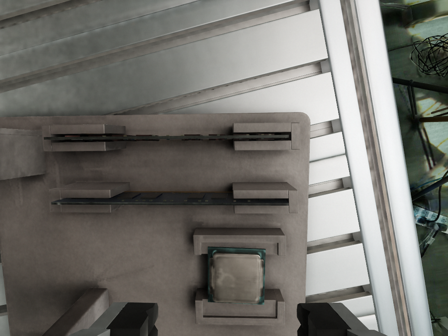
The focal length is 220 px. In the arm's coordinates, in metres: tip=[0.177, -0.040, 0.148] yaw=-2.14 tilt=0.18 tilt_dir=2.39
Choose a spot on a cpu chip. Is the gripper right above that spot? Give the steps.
Cpu chip: pixel (243, 269)
Going straight down, the gripper lands at: (229, 243)
Error right in the image ≈ 0.009 m
Error up in the image ≈ -0.014 m
Image right, in the arm's axes = (cos(yaw), sin(yaw)) = (cos(-2.14), sin(-2.14)) = (-0.539, -0.842)
Image up, in the arm's axes = (-sin(yaw), cos(yaw)) = (0.842, -0.539)
Move = error right * image right + error up * image up = 0.009 * (-0.539, -0.842) + (-0.014) * (0.842, -0.539) = (-0.017, 0.000) m
Goal = tip + move = (0.177, -0.040) + (-0.017, 0.000) = (0.160, -0.040) m
Length of the move = sqrt((-0.017)^2 + 0.000^2) = 0.017 m
Lined up (within 0.02 m)? 0.017 < 0.02, so yes
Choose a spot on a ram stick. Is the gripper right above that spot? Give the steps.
Ram stick: pixel (211, 137)
Going straight down, the gripper lands at: (229, 243)
Error right in the image ≈ -0.010 m
Error up in the image ≈ 0.067 m
Image right, in the arm's axes = (cos(yaw), sin(yaw)) = (cos(-2.14), sin(-2.14)) = (-0.539, -0.842)
Image up, in the arm's axes = (-sin(yaw), cos(yaw)) = (0.842, -0.539)
Move = error right * image right + error up * image up = -0.010 * (-0.539, -0.842) + 0.067 * (0.842, -0.539) = (0.062, -0.028) m
Goal = tip + move = (0.177, -0.040) + (0.062, -0.028) = (0.239, -0.068) m
Length of the move = sqrt(0.062^2 + (-0.028)^2) = 0.068 m
Lined up (within 0.02 m)? 0.068 >= 0.02, so no
